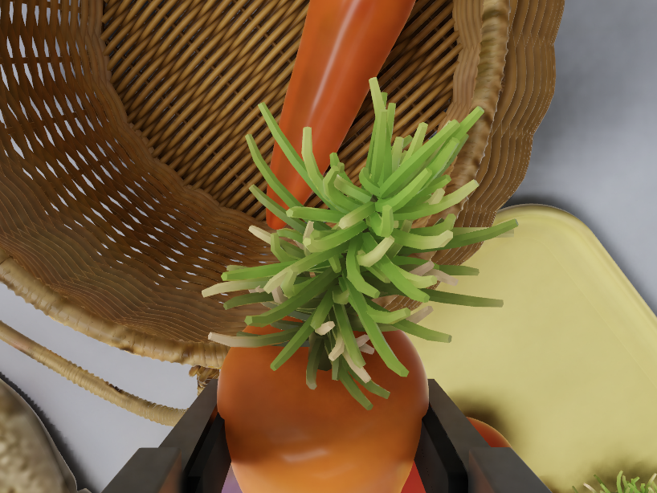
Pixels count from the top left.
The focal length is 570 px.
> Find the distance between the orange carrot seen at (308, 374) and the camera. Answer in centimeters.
approximately 9.6 cm
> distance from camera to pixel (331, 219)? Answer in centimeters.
approximately 8.9 cm
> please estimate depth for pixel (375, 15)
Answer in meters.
approximately 0.234 m
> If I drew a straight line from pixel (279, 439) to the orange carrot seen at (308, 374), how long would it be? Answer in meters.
approximately 0.015 m
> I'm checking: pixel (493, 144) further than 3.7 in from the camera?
yes
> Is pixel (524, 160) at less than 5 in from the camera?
no
